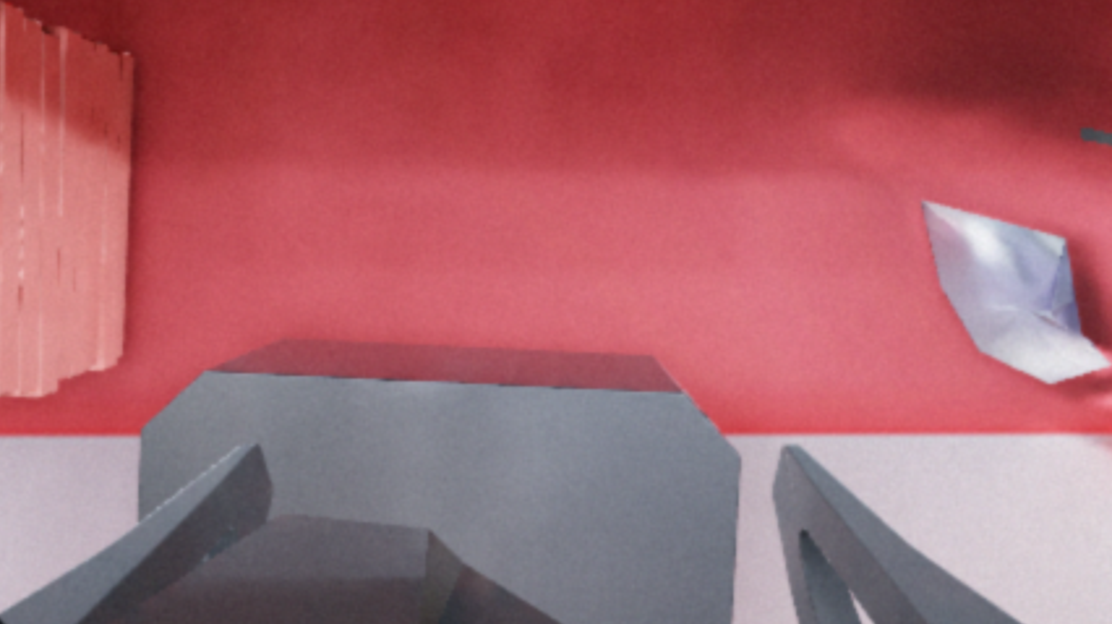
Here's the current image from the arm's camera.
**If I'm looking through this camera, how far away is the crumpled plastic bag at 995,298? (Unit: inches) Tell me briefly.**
Looking through the camera, the crumpled plastic bag at 995,298 is about 36.1 in away.

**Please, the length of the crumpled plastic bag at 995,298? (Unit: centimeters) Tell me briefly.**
The maximum extent of the crumpled plastic bag at 995,298 is roughly 24.3 cm.

